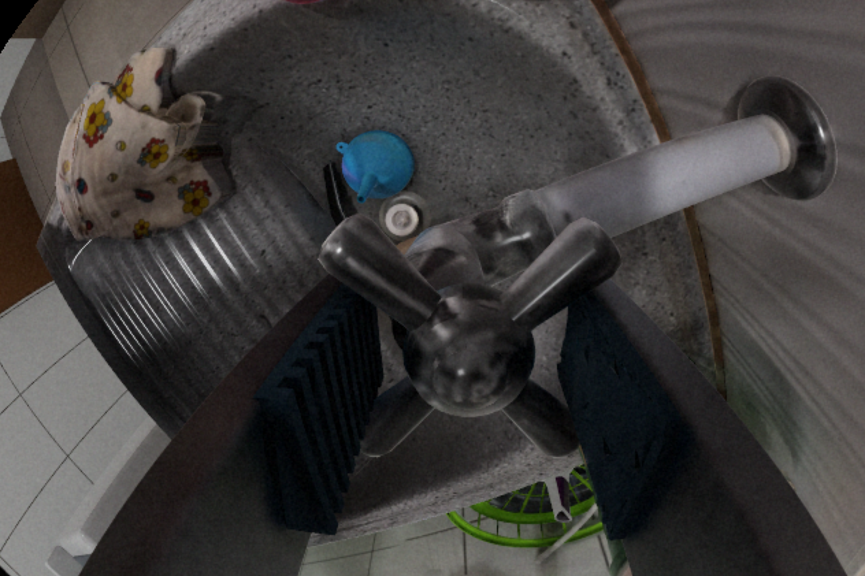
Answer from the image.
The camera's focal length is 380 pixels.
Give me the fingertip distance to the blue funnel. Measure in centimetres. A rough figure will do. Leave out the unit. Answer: 32
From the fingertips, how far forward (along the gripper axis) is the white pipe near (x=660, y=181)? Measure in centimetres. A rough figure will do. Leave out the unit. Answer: 4
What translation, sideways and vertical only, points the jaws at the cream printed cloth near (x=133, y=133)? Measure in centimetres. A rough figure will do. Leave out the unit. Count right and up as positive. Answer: -25, 9
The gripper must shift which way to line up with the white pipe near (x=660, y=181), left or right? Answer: right
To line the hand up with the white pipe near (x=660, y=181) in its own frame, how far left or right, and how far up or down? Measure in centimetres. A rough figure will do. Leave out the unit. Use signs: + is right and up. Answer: 6, 3
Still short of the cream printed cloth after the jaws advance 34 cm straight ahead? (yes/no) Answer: No
